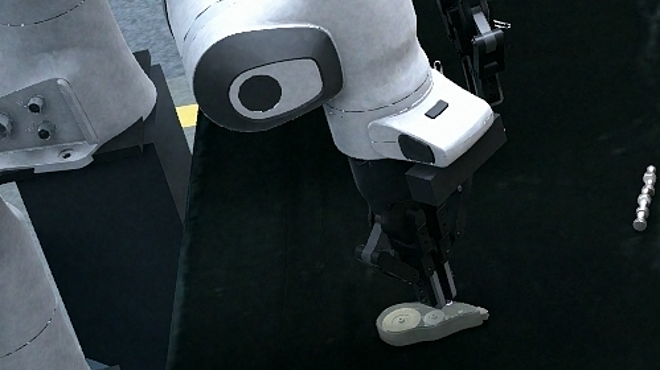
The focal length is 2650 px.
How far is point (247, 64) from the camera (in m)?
1.945
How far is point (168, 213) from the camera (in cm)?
255.3
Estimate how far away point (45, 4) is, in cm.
243.8
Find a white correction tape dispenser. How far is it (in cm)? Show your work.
Pixel: (402, 331)
Edges: (377, 328), (486, 309)
Span in the image = sqrt((486 - 377)^2 + (328 - 309)^2) = 111 px
True span: about 9.1 cm
Depth = focal length * true span / span in the image = 2650 * 9.1 / 111 = 217.3 cm
